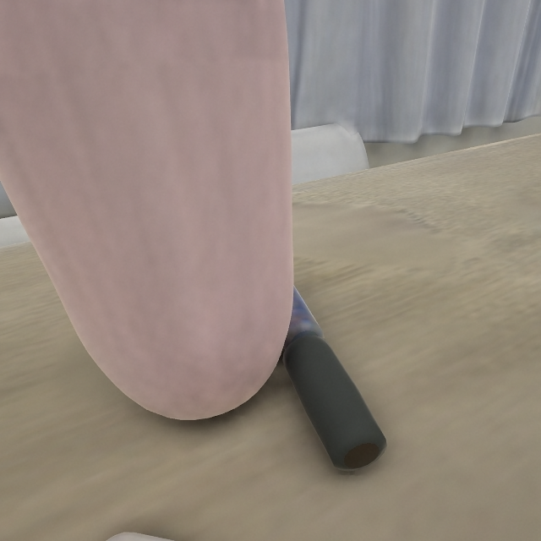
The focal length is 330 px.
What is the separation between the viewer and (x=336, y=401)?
9.3 centimetres

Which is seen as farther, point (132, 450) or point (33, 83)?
point (132, 450)

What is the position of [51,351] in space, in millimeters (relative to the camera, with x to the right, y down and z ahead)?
(-100, 37, 153)

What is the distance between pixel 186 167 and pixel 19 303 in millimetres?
189

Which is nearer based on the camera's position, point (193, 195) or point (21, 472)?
point (193, 195)

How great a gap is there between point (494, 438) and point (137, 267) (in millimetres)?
111

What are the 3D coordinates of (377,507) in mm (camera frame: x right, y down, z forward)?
(28, 61, 86)

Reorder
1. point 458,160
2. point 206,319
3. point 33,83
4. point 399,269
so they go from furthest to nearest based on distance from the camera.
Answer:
point 458,160 > point 399,269 > point 206,319 > point 33,83

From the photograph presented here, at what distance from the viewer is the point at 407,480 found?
9.1 centimetres

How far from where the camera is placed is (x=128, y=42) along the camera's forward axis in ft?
0.166

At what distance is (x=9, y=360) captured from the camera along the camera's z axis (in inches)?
5.87

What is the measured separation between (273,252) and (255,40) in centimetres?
4.4

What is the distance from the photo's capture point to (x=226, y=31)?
0.186 feet

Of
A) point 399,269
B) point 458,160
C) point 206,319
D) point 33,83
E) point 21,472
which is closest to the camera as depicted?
point 33,83

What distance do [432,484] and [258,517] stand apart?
4.7 centimetres

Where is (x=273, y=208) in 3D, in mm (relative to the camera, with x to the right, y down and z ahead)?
(1, -15, 79)

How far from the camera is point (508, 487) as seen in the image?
87 millimetres

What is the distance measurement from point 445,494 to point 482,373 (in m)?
0.051

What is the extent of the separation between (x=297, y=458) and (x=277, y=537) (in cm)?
2.1

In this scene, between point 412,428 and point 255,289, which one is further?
point 412,428

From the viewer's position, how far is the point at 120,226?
2.49 inches

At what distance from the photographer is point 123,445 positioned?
0.107 metres

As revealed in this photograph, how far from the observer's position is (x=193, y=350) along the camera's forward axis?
0.265ft
